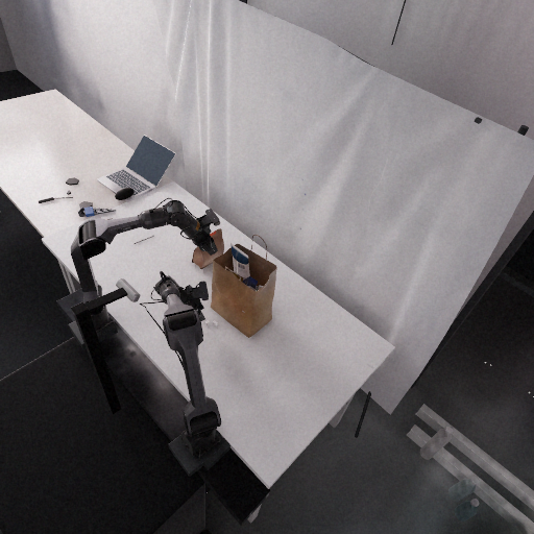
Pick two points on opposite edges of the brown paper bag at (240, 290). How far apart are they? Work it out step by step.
Actual size ≈ 23.4 cm
Endpoints: (211, 288), (274, 293)
Size in pixels = √((274 − 211)² + (293 − 288)²) = 63 px
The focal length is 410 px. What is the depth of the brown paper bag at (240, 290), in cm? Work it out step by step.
Distance from the camera = focal length × actual size ÷ size in pixels = 410 × 23.4 ÷ 63 = 152.3 cm
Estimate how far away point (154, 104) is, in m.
2.786
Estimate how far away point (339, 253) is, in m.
1.705
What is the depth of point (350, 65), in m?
1.262
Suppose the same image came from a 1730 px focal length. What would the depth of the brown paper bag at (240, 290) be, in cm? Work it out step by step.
Distance from the camera = focal length × actual size ÷ size in pixels = 1730 × 23.4 ÷ 63 = 642.6 cm
